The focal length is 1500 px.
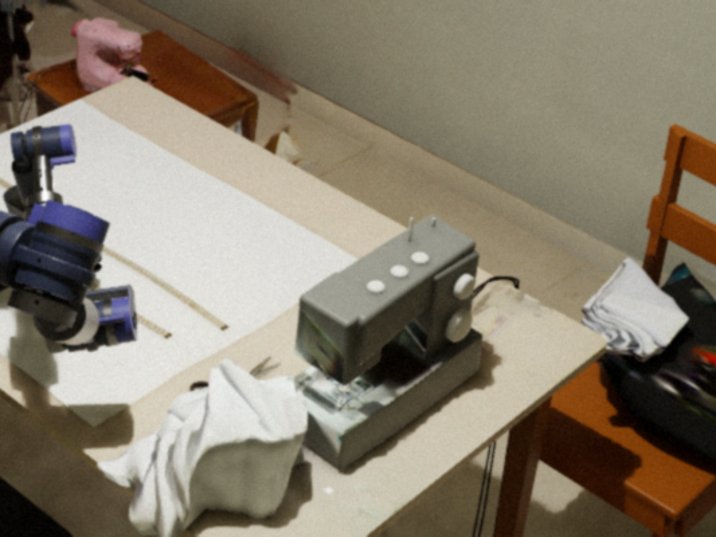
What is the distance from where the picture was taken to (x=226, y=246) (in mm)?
3027

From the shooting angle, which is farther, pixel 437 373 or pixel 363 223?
pixel 363 223

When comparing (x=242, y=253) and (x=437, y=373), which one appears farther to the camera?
(x=242, y=253)

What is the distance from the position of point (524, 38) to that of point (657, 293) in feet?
4.446

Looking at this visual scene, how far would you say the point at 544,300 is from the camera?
4295 millimetres

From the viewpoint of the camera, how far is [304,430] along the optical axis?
94.98 inches

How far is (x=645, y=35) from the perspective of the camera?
3984 mm

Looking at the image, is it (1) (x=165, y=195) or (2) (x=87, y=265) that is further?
(1) (x=165, y=195)

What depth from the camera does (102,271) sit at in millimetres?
2933

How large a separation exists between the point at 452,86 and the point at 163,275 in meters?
1.824

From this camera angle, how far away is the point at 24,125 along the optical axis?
10.948ft

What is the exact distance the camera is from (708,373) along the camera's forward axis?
3.041m

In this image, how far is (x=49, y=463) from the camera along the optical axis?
364.6 centimetres

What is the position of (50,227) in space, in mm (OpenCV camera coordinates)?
(-417, -56, 2040)

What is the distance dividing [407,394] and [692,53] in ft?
5.645

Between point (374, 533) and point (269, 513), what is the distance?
6.83 inches

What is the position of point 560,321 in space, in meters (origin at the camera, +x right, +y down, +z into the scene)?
(0.393, 0.103, 2.906)
